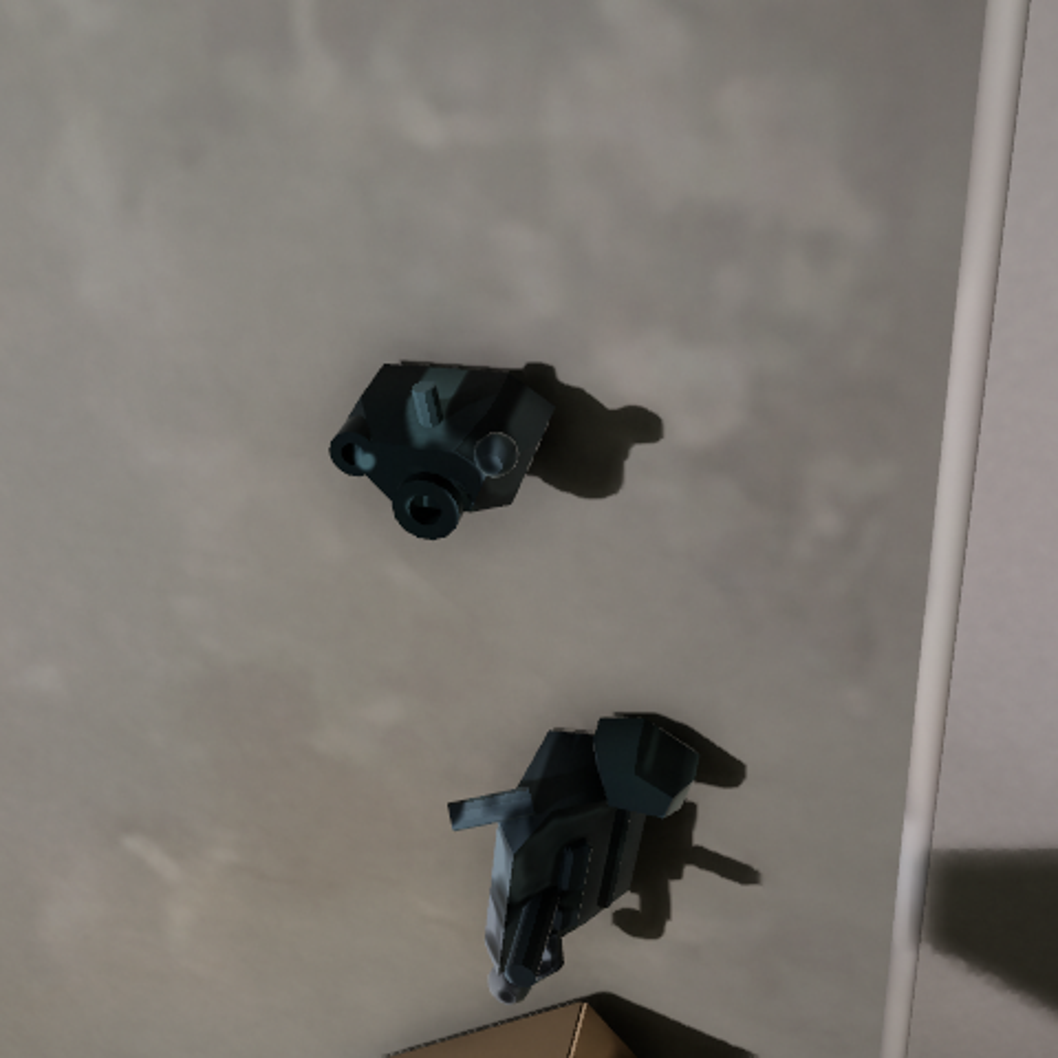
- proximity winner the dark back block at (408,444) vs the dark angular block at (558,873): The dark back block
- the dark back block at (408,444) grip opening: 16 mm
